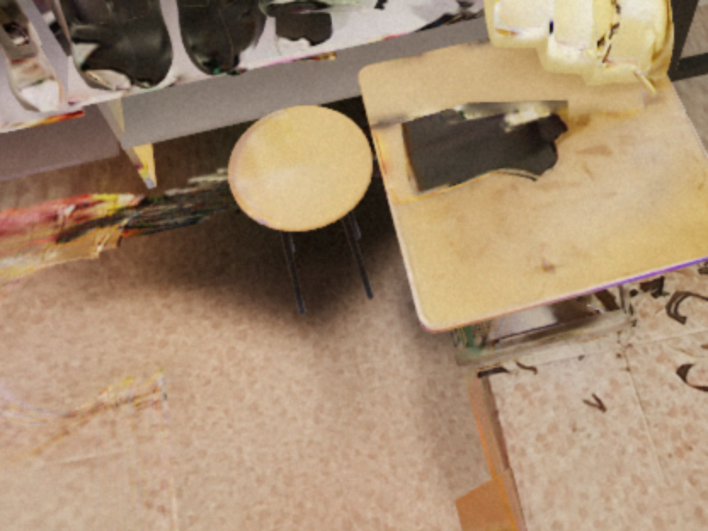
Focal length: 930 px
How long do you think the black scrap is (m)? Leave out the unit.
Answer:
0.32
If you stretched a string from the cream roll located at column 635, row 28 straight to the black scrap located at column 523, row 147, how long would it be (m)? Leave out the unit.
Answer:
0.29
